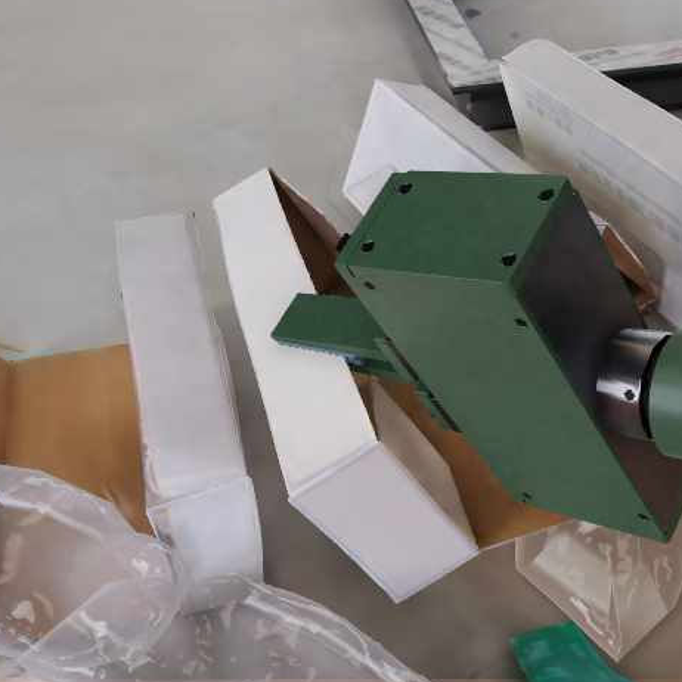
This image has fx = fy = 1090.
[INFO] farther item, the point at [415, 368] vs the clear plastic wrap seen at [73, 580]: the clear plastic wrap seen at [73, 580]
[INFO] the point at [132, 53] depth estimate: 1057 mm
[INFO] the point at [259, 15] to the clear plastic wrap seen at [73, 580] dist: 752 mm
[INFO] the point at [332, 25] distance to camera: 1088 mm
[INFO] camera range to the point at [511, 569]: 552 mm
